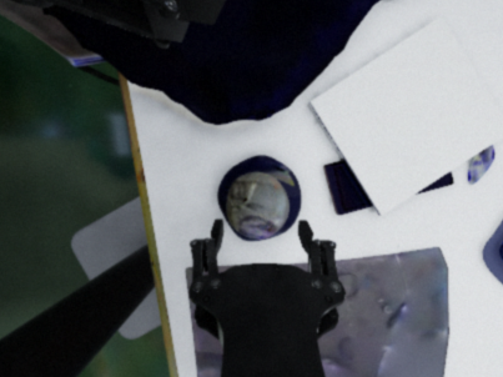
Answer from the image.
Relative to where the jaws point in the wrist view, the white square slab at <428, 97> is 11 cm up.
The white square slab at <428, 97> is at a depth of 25 cm.
In the tool frame, the surface at <431, 255> is offset from the fingertips by 24 cm to the right, 9 cm down and 6 cm forward.
In the end effector frame, the vertical misalignment between the approach axis and the surface at <192, 96> is 11 cm up.
